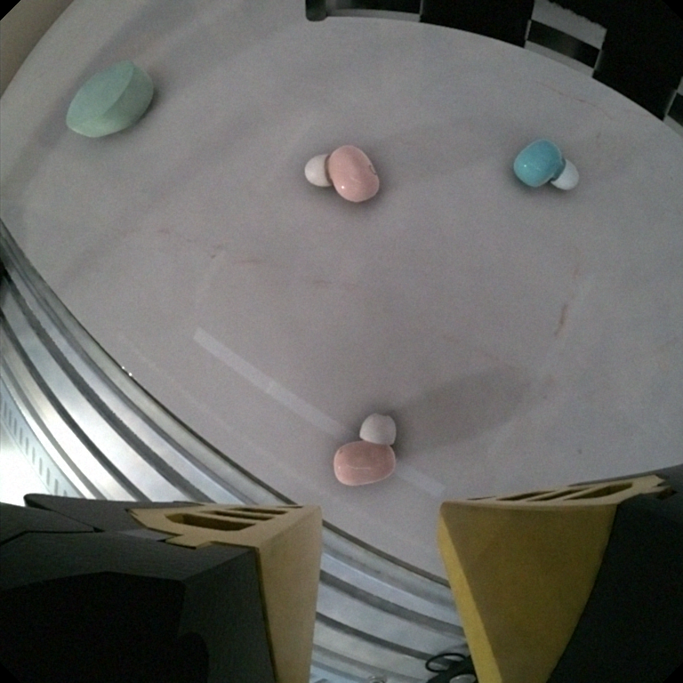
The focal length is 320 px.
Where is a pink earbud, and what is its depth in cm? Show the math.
Location: (364, 457)
Edges: (339, 449), (392, 449)
Apparent span = 392 - 339 = 53 px
Real span: about 1.8 cm
Depth = focal length * real span / apparent span = 320 * 1.8 / 53 = 10.9 cm
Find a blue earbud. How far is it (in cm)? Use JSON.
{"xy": [541, 162], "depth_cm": 8.6}
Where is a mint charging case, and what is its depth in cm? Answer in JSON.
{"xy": [91, 113], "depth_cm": 10.2}
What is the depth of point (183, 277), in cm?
12.3
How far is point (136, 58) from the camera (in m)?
0.13
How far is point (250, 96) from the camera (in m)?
0.12
